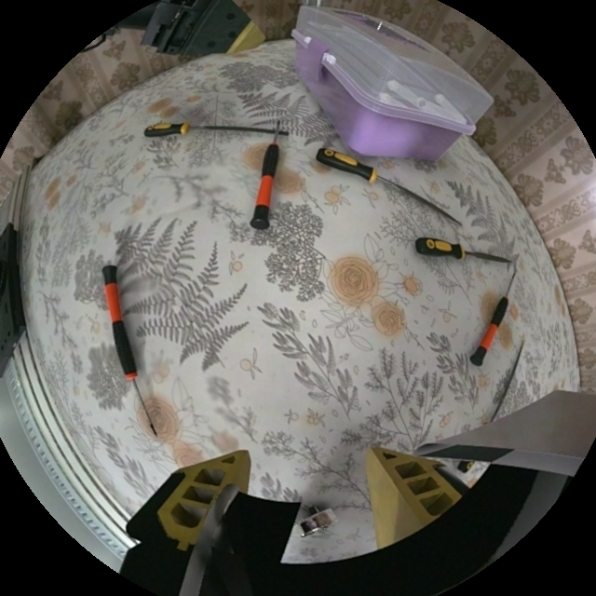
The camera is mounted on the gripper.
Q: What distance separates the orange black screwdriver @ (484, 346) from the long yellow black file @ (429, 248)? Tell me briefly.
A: Best guess: 4.4 inches.
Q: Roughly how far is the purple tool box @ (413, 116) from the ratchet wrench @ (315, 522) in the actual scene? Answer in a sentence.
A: I'd say 13.4 inches.
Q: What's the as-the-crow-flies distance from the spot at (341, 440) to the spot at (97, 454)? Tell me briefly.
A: 9.2 inches or so.
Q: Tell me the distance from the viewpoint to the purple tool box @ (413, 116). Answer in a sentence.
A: I'd say 5.2 inches.
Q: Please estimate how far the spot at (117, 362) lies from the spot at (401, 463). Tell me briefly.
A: roughly 8.1 inches
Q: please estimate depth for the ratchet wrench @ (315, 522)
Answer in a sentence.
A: I'd estimate 4.4 inches.
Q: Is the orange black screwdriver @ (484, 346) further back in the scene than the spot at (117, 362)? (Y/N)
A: Y
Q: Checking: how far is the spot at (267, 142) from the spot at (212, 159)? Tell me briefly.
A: Just about 2.3 inches.
